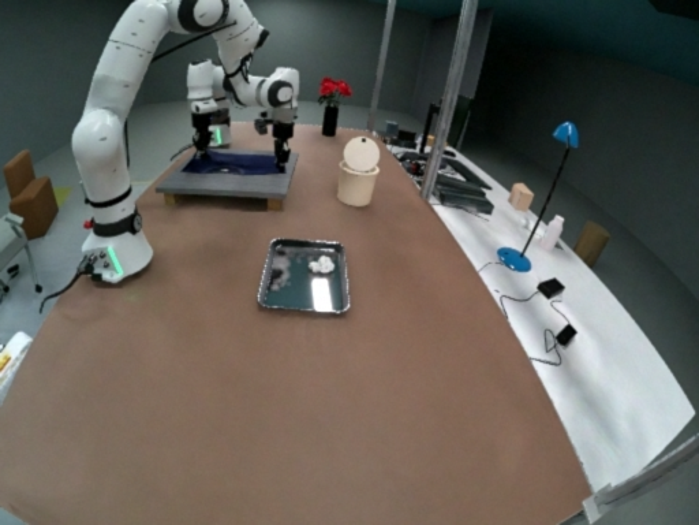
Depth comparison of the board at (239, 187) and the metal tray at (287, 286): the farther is the board.
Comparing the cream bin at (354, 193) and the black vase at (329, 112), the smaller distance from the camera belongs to the cream bin.
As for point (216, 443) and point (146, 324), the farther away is point (146, 324).
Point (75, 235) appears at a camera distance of 185.5 cm.
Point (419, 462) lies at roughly 41.8 cm from the camera.
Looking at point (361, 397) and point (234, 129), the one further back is point (234, 129).
